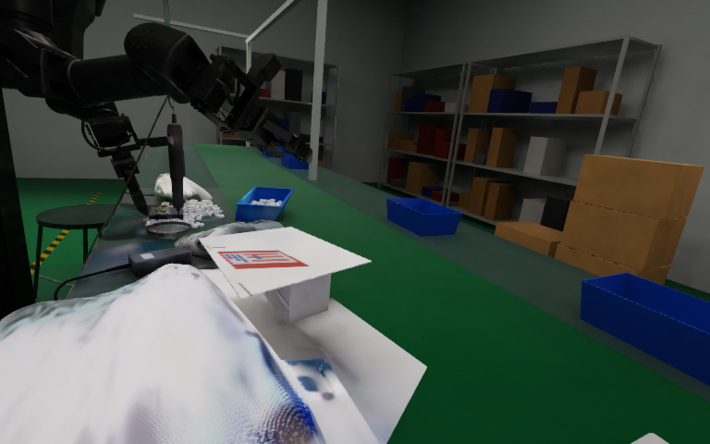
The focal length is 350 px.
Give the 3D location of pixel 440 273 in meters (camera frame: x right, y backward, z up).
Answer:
(0.213, -0.882, -0.128)

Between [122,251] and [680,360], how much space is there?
3.662 ft

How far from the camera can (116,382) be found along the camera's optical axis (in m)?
0.358

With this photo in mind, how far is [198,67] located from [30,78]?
0.273m

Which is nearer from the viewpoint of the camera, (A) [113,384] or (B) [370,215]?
(A) [113,384]

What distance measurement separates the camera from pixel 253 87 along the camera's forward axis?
664mm

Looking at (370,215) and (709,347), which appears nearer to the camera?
(709,347)

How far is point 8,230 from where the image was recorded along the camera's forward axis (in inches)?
36.19

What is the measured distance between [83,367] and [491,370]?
52.2 cm

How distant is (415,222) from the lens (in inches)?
46.85

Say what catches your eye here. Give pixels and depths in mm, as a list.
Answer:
- grey round tray (171, 229): 975 mm
- printed white card (242, 258): 608 mm
- blue bin (243, 213): 1149 mm

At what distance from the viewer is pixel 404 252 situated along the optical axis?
1.004 metres

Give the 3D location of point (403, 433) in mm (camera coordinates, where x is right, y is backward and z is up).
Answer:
(56, -406, -242)

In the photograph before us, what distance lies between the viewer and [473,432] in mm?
417

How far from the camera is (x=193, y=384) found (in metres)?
0.351

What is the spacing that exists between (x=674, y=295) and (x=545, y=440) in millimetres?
503

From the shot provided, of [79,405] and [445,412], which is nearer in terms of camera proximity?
[79,405]

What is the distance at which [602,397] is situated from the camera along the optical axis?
19.50 inches
